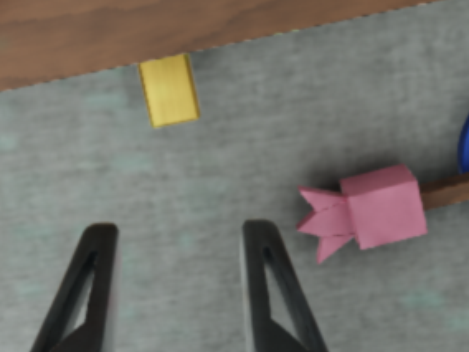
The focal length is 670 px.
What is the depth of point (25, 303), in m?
0.186
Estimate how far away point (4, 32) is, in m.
0.102
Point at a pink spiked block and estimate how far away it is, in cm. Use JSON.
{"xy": [395, 218], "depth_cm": 16.5}
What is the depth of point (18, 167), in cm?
17.4
